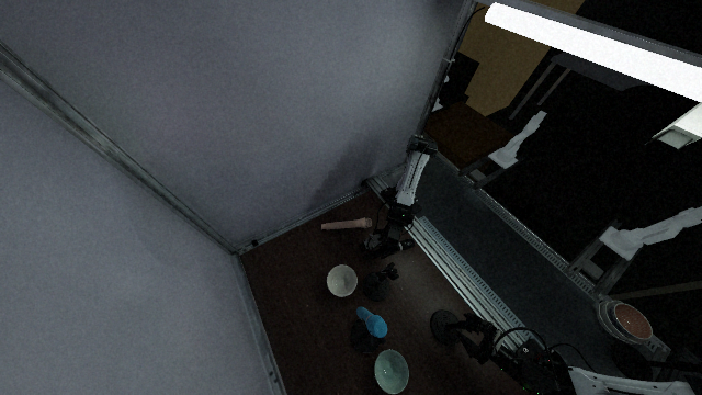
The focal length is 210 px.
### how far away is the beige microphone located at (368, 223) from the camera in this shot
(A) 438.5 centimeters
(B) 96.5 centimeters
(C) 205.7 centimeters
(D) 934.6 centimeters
(B) 96.5 centimeters

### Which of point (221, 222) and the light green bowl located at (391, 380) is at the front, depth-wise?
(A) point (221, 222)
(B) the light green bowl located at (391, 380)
(B) the light green bowl located at (391, 380)

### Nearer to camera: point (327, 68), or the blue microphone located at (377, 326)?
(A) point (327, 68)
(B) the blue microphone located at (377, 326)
(B) the blue microphone located at (377, 326)

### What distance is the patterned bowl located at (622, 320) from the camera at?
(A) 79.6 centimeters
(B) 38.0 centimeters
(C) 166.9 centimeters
(A) 79.6 centimeters

